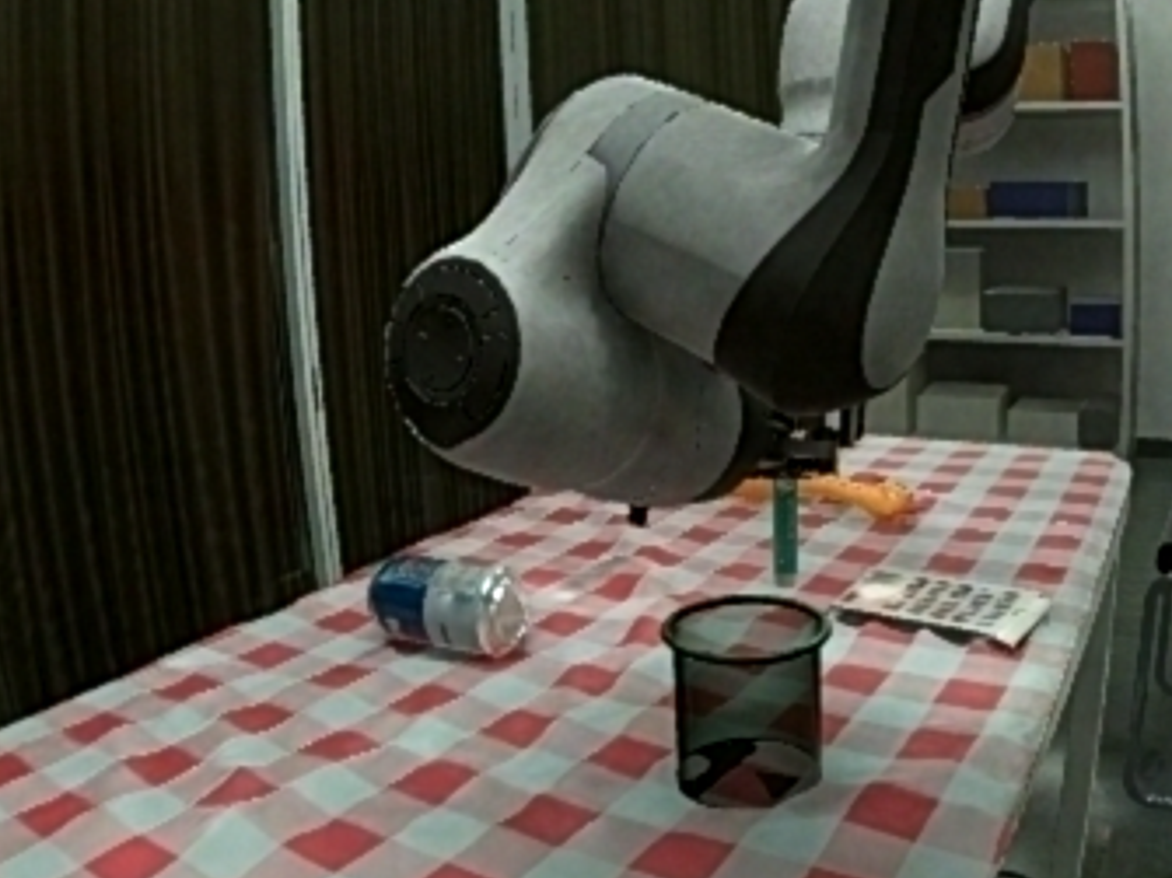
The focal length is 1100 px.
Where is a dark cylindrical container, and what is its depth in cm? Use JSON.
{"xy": [771, 680], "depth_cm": 53.4}
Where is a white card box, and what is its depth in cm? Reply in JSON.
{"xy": [953, 606], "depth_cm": 79.2}
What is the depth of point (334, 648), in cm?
80.1
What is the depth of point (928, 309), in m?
0.393
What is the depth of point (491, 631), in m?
0.759
